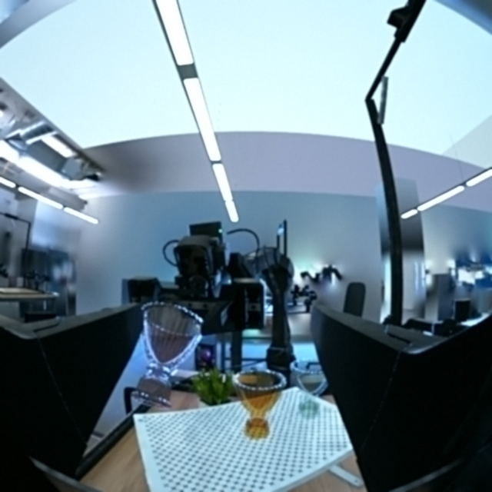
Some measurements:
Question: sideways + vertical offset from gripper axis to the translucent glass container near (172, 344)
Answer: Left: 5.8 cm and down: 7.6 cm.

Question: sideways + vertical offset from gripper axis to the point at (161, 478)
Answer: Left: 8.3 cm and down: 22.9 cm.

Question: sideways + vertical offset from gripper axis to the amber glass container near (256, 383)
Answer: Right: 2.3 cm and down: 19.9 cm.

Question: sideways + vertical offset from gripper axis to the white perforated metal shelf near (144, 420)
Answer: Left: 14.6 cm and down: 26.2 cm.

Question: sideways + vertical offset from gripper axis to the point at (134, 418)
Answer: Left: 16.2 cm and down: 26.2 cm.

Question: sideways + vertical offset from gripper axis to the point at (227, 435)
Answer: Left: 1.8 cm and down: 26.1 cm.

Question: Forward gap along the gripper's axis between gripper tips and the white perforated metal shelf?
Answer: 15.7 cm.

